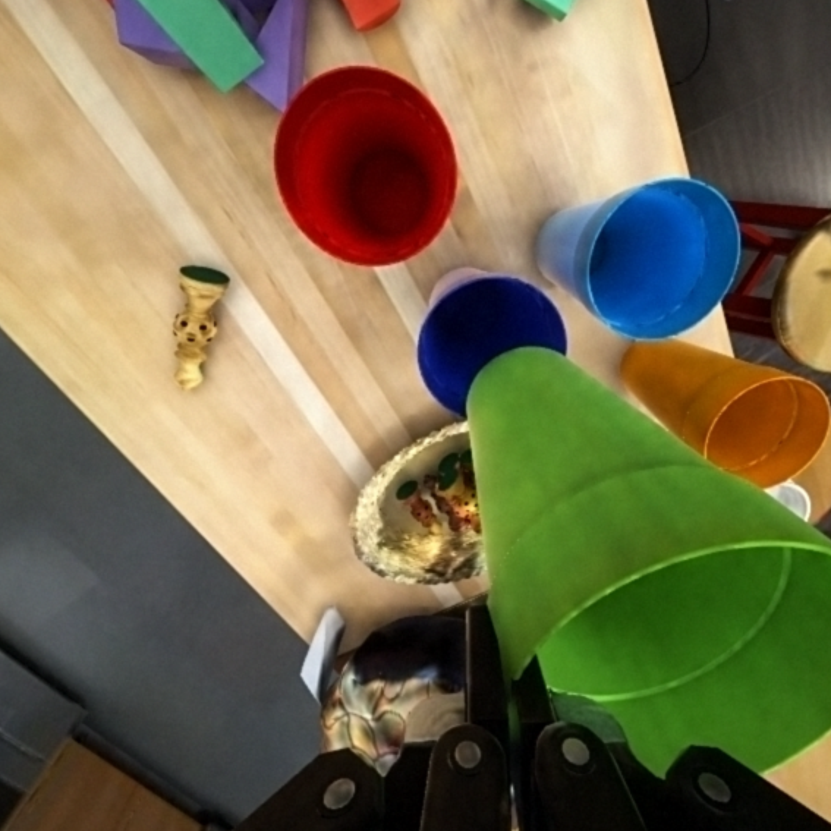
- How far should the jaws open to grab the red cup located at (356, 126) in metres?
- 0.089 metres.
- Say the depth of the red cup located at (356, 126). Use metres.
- 0.256 metres.
